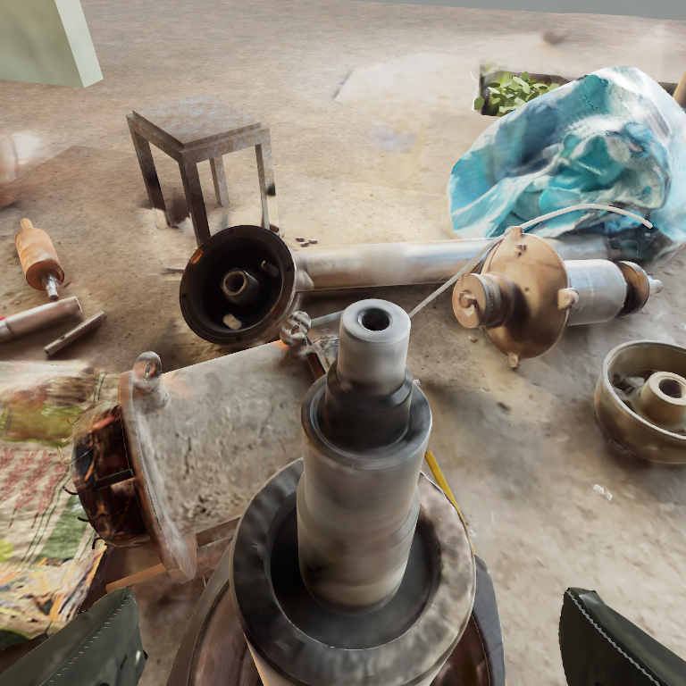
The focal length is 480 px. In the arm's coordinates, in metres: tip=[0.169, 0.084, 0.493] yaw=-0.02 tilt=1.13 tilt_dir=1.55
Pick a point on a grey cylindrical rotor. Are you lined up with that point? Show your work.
Grey cylindrical rotor: at (355, 519)
Spot straight below the gripper: below the picture
Error right in the picture ≈ 0.003 m
Error up in the picture ≈ 0.037 m
Picture right, in the arm's axes = (cos(yaw), sin(yaw)) = (cos(-0.02), sin(-0.02)) = (1.000, -0.020)
Picture up, in the arm's axes = (-sin(yaw), cos(yaw)) = (0.020, 1.000)
Move = error right × picture right + error up × picture up = 0.003 × (1.000, -0.020) + 0.037 × (0.020, 1.000) = (0.004, 0.037) m
New position = tip + move = (0.169, 0.084) + (0.004, 0.037) = (0.173, 0.121) m
Length of the move = √(0.004² + 0.037²) = 0.037 m
Lined up (within 0.02 m)? 0.037 ≥ 0.02, so no
